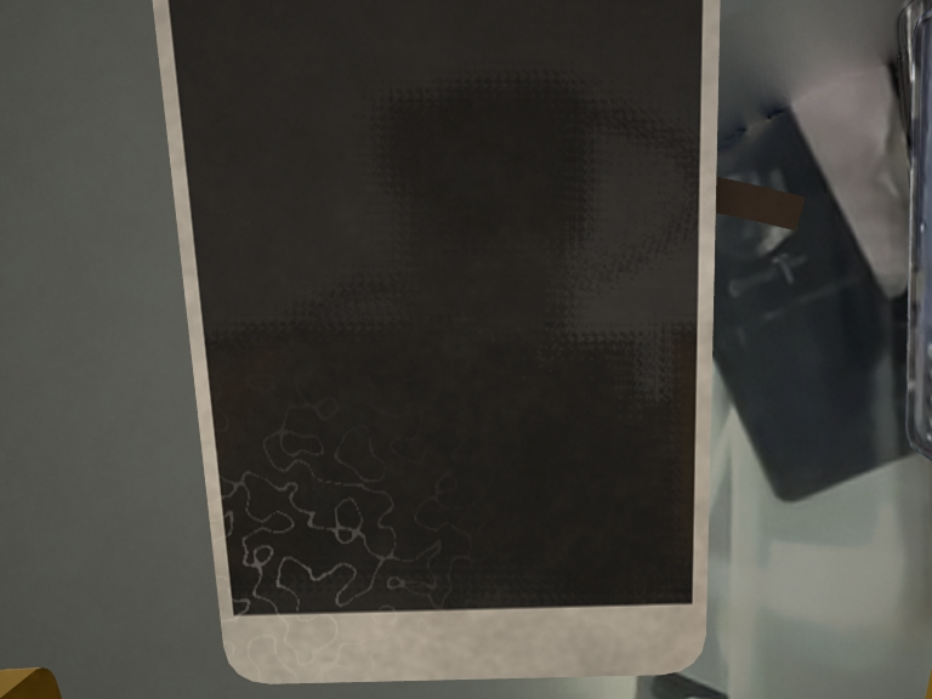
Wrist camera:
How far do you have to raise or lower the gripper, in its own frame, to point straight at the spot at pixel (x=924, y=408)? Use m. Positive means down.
0.073

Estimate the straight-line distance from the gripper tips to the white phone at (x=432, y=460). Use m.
0.036

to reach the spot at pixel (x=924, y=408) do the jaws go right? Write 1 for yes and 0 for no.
1

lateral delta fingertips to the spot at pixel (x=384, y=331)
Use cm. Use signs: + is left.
1.5

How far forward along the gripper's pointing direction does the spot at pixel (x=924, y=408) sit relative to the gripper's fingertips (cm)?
20.0

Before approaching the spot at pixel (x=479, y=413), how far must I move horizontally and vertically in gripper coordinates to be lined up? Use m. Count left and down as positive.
0.001, -0.015

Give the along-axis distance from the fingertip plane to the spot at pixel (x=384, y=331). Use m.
0.038

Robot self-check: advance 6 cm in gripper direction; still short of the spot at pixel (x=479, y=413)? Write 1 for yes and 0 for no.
0

